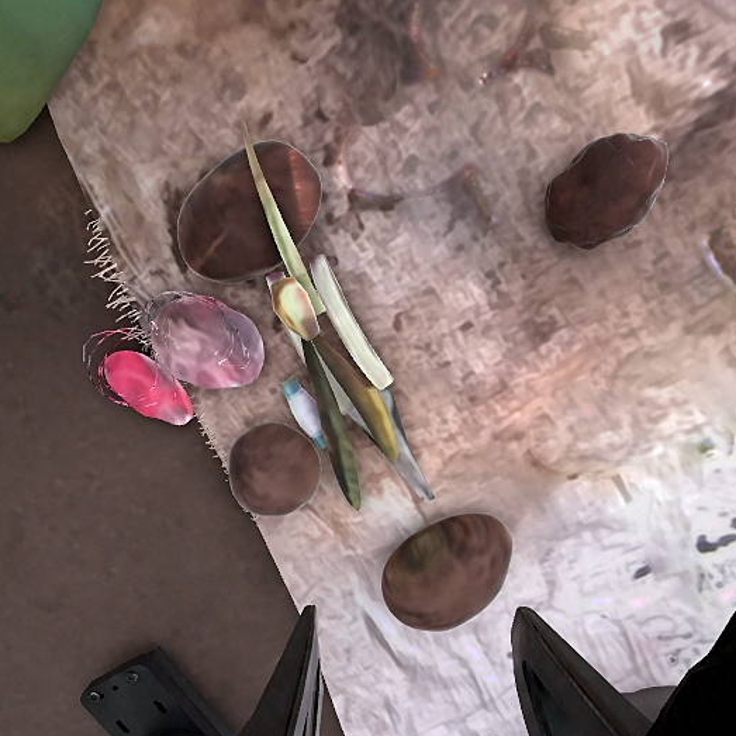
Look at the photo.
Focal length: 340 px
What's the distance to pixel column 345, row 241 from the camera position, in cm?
Close to 24.5 centimetres.
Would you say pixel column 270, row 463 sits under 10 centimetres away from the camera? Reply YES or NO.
NO.
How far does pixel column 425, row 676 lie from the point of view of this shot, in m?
Around 0.288 metres.
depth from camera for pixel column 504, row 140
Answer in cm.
Around 24.0 centimetres.
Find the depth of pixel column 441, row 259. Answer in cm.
Pixel column 441, row 259 sits about 25.1 centimetres away.
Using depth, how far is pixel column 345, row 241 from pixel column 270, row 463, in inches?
About 6.4 inches, straight-line.
